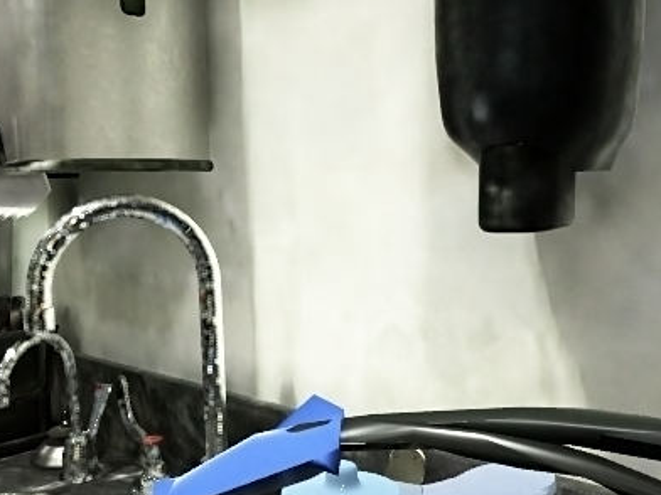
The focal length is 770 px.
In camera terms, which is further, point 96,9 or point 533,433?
point 96,9

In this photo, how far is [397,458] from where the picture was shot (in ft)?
1.830

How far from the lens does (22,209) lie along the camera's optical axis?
2.242ft

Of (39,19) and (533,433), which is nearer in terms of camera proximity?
(533,433)

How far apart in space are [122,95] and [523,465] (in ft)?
2.012

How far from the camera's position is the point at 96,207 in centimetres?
60.3

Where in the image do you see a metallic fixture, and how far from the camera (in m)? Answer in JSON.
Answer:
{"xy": [157, 441], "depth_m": 0.727}

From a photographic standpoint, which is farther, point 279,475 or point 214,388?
point 214,388

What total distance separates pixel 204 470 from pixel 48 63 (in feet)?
1.892

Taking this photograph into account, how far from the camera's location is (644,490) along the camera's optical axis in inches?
3.15

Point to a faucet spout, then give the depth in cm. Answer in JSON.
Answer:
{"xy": [42, 280], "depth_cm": 59.1}

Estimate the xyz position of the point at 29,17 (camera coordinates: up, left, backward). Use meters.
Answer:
(0.175, 0.228, -0.599)

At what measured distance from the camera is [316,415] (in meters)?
0.093

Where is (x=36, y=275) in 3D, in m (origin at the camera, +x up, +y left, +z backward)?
(-0.021, 0.222, -0.589)

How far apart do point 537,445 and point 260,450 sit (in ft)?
0.101

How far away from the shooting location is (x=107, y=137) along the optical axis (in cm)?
63.8

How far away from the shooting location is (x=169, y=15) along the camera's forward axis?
0.681 meters

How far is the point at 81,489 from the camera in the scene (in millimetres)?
789

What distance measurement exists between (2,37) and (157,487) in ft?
1.998
